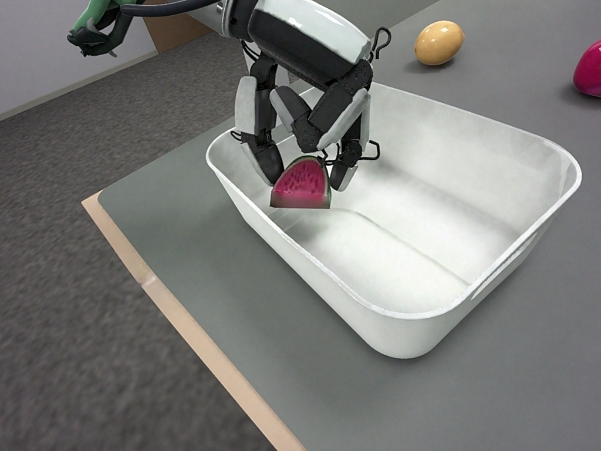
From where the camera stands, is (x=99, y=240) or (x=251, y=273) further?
(x=99, y=240)

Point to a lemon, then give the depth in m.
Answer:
(428,42), 0.549 m

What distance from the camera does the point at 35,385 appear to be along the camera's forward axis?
114.4 cm

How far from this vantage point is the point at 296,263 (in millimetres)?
279

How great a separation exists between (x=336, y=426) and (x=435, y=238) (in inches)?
7.61

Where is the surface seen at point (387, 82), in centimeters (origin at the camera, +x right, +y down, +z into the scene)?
(15.2, -25.0, 57.6)

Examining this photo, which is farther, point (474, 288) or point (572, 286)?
point (572, 286)

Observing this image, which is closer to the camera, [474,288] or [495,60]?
[474,288]

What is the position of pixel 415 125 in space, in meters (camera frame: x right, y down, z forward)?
(0.125, -0.108, 0.356)

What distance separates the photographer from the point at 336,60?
0.714 feet

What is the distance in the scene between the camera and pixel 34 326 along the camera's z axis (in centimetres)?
131.9

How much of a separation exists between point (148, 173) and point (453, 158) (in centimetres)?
41.8

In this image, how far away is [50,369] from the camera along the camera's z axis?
117.8cm

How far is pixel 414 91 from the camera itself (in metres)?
0.54

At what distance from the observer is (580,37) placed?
1.886 ft

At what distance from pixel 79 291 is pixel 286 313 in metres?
1.46

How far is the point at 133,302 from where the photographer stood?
1.32 metres

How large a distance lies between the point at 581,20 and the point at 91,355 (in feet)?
5.41
